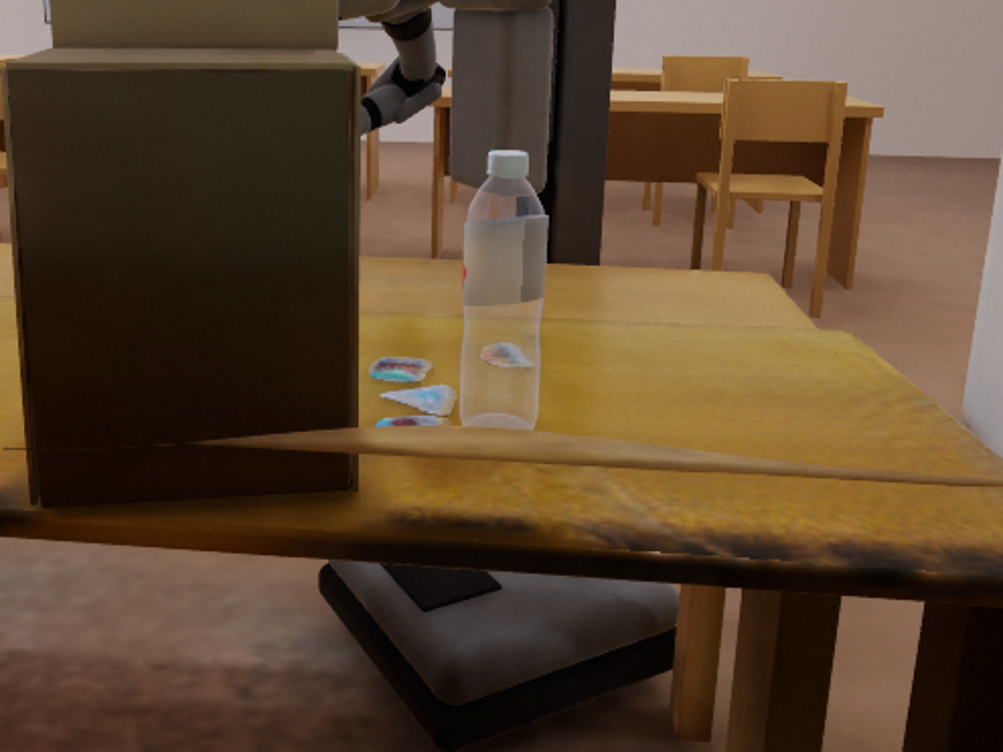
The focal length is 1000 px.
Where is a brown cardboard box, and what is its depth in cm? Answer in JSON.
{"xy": [157, 179], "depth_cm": 64.3}
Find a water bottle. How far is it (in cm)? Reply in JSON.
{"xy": [505, 380], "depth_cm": 79.1}
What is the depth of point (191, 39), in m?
0.762
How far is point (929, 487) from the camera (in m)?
0.741
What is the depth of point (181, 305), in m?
0.664
